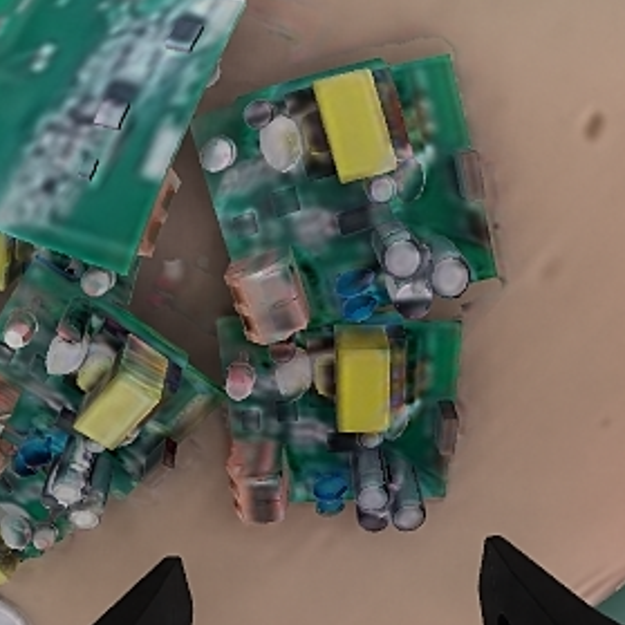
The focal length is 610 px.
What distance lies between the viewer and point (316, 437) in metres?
0.13

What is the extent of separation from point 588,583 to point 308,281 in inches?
4.65

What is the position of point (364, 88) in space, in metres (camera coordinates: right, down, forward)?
(0.007, -0.036, 0.093)

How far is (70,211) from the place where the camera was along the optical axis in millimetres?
83

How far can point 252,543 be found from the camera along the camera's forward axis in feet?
0.48

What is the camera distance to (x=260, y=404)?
0.13 metres

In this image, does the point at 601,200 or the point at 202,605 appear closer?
the point at 601,200

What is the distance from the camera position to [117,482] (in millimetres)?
135

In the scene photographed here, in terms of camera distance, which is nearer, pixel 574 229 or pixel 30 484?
pixel 574 229

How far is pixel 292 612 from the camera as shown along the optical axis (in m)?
0.15

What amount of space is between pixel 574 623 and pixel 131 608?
65 millimetres

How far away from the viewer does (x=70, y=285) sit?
0.11 meters

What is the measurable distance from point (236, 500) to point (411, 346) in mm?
49

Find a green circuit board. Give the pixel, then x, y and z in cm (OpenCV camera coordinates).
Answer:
(301, 442), at (-0.3, 2.8, 13.0)

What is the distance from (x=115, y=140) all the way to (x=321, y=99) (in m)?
0.03

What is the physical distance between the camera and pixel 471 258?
0.11 meters

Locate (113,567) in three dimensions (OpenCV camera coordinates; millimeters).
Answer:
(-56, 67, 150)

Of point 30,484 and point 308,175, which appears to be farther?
point 30,484
